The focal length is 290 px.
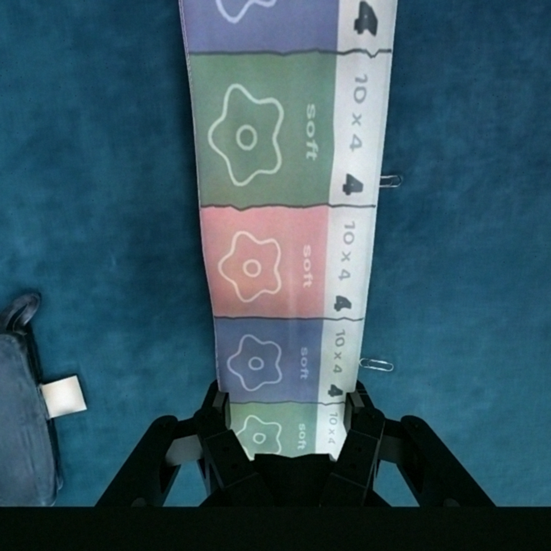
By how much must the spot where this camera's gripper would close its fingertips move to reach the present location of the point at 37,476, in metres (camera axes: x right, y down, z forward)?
(-0.187, 0.082, 0.033)

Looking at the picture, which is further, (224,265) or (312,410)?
(312,410)

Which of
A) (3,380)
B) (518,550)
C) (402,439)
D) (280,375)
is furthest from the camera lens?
(3,380)

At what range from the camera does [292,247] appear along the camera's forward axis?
13.2 centimetres

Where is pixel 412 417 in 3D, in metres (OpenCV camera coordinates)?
(0.066, 0.068, 0.141)

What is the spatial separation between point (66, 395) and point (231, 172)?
0.227 metres

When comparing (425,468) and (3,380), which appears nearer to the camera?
(425,468)

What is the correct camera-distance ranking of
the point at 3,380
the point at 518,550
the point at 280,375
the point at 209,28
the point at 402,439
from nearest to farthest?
1. the point at 518,550
2. the point at 209,28
3. the point at 402,439
4. the point at 280,375
5. the point at 3,380

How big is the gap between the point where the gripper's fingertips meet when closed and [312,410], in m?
0.026

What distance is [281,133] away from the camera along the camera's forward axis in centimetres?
11.6

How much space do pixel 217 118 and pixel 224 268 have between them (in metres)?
0.062

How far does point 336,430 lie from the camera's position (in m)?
0.172

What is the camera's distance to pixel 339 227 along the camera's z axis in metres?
0.128

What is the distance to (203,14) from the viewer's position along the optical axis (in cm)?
10.3

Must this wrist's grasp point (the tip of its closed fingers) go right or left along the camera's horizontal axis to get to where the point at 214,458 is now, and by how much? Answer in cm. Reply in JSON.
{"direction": "left", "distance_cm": 3.0}

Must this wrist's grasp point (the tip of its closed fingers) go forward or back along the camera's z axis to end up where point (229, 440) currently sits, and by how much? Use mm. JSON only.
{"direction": "back", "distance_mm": 68}

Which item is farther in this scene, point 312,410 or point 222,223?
point 312,410

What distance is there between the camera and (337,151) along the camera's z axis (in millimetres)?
118

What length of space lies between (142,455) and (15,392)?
15.9cm

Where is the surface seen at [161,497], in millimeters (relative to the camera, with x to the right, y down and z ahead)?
(-47, 92, 121)

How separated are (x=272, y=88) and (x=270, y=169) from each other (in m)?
0.029

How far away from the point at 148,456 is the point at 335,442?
108 millimetres

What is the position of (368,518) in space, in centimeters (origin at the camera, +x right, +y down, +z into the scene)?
(1.0, 2.5, 3.1)

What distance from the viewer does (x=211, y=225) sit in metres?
0.128

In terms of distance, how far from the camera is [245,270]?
0.136 meters

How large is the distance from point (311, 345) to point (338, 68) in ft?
0.395

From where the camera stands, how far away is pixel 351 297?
14.0 cm
